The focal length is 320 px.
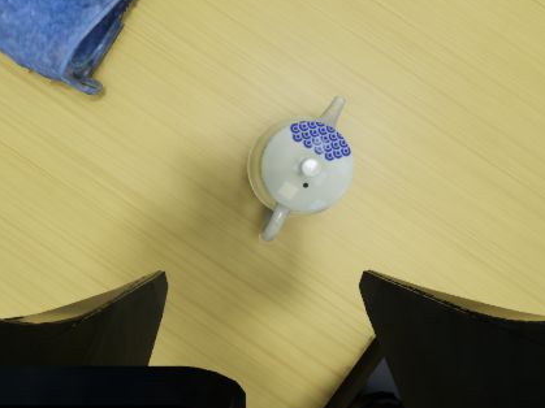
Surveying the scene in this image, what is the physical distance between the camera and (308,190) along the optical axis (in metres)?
0.21

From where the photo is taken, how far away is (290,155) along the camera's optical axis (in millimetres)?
211

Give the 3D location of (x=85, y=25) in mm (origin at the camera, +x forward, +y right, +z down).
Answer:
(222, -149, -142)

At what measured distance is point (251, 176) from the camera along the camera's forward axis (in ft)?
0.83

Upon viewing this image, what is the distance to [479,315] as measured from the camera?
0.264 feet

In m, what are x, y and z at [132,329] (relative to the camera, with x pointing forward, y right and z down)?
(0.102, -0.047, 0.039)

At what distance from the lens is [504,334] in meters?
0.07

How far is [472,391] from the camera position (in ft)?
0.28

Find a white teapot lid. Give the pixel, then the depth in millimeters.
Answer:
(312, 169), 201 millimeters

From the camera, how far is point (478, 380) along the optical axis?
82mm

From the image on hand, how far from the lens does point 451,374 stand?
3.59 inches

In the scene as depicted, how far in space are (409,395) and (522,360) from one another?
54 millimetres

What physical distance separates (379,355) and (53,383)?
305mm
